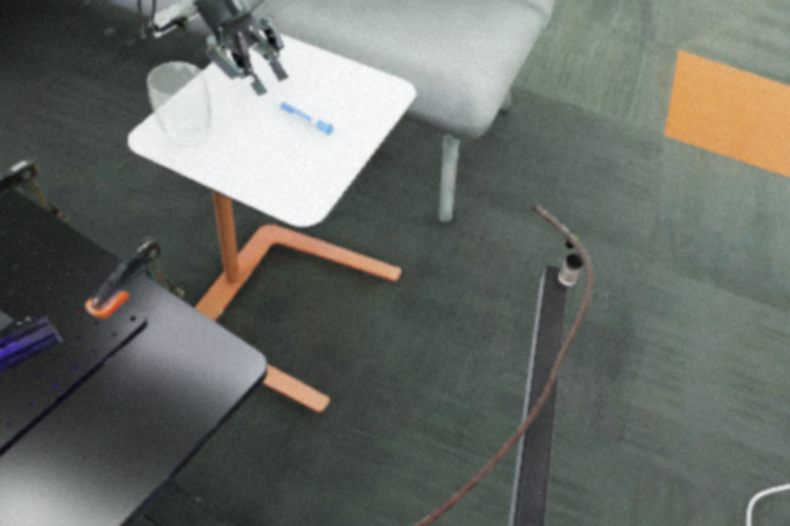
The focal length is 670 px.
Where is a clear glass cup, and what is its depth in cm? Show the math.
Pixel: (179, 82)
Endpoints: (171, 63), (191, 143)
Size in the image = √((191 - 171)² + (143 - 63)²) = 82 px
Actual size ≈ 12.5 cm
Depth = focal length × actual size / size in the image = 670 × 12.5 / 82 = 102.1 cm
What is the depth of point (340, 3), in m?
1.726
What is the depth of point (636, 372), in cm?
172.1
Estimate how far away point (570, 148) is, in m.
2.216
